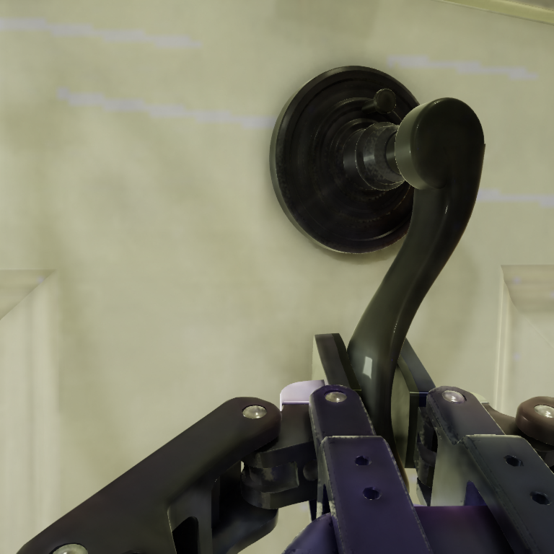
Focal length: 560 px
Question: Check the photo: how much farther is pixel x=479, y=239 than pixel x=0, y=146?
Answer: Close to 6.7 cm.

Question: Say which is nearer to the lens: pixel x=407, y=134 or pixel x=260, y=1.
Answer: pixel x=407, y=134

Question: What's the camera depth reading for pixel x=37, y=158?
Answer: Approximately 16.4 cm.

